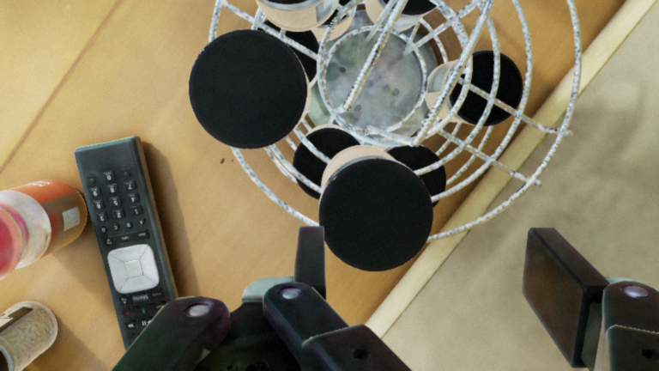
Q: What depth does the camera see the red capped bottle at x=36, y=206 at (centimeters)?
A: 39.3
Q: What depth would a depth sensor at the camera report for the black remote control at x=134, y=228 (centimeters)?
A: 43.9
Q: Distance of the spice bottle at x=19, y=337 from the lens (centimeters)?
A: 42.3
Q: need distance the spice bottle at x=19, y=337 to the red capped bottle at x=36, y=206
Give it in centimeters.
A: 10.4
Q: What distance is the spot at x=97, y=257 from the camera at (centimeters)?
A: 46.9
Q: Report the point-to-point distance between the spot at x=129, y=227 and the spot at x=97, y=257. Give it in centimeters.
A: 5.5
Q: What's the distance from my viewpoint to the spot at x=361, y=142 (centimeters)?
A: 44.4
Q: From this vantage point, how far off is the spot at x=485, y=244 (centimeters)?
A: 38.6
